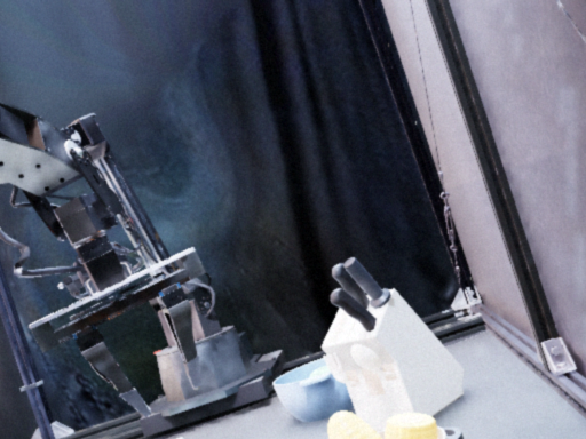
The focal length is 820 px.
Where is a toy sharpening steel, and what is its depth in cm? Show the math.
Location: (374, 295)
Edge pixels: (344, 262), (385, 303)
Size in pixels = √((385 − 344)² + (303 − 262)²) = 58 px
True size ≈ 5.7 cm
Distance from the camera = focal length × true size / size in pixels = 820 × 5.7 / 58 = 80.6 cm
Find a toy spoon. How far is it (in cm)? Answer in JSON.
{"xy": [369, 358], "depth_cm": 76.4}
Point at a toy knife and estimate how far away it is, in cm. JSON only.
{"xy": [364, 319], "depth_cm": 76.9}
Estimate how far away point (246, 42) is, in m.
1.38
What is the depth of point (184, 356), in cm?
71.5
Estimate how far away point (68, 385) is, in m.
1.39
